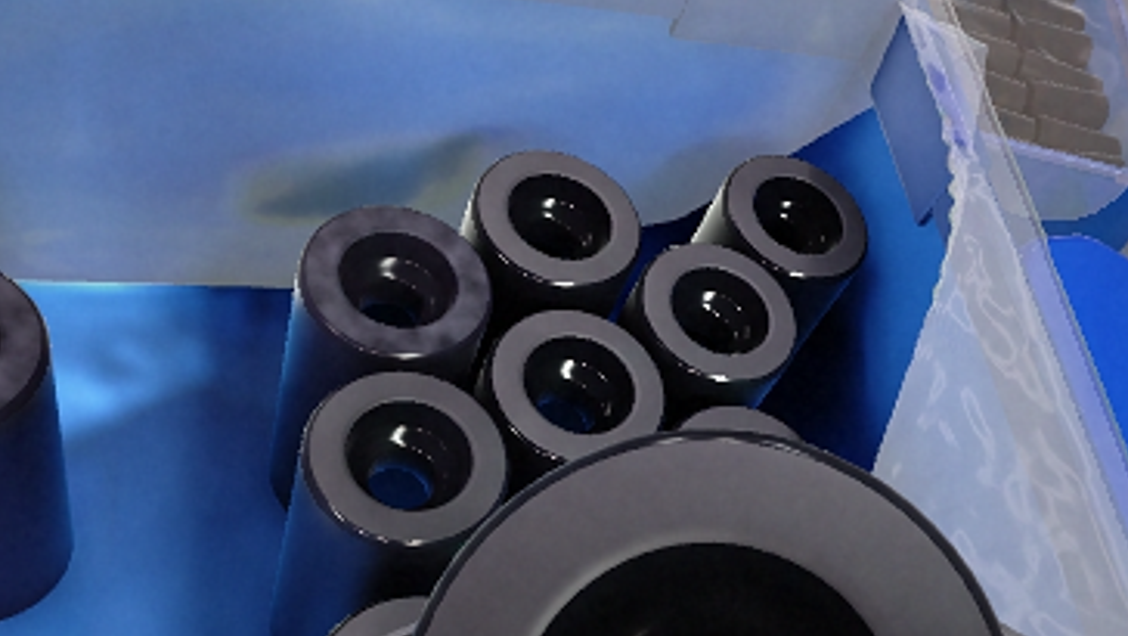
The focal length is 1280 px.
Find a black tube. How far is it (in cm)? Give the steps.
Location: (813, 262)
Edge pixels: (731, 173), (839, 291)
Size in the image = sqrt((839 - 731)^2 + (291 - 173)^2) = 160 px
True size: about 5.1 cm
Depth = focal length * true size / size in the image = 1280 * 5.1 / 160 = 40.8 cm
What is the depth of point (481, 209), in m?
0.37
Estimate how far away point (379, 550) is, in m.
0.31
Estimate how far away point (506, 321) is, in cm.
38.0
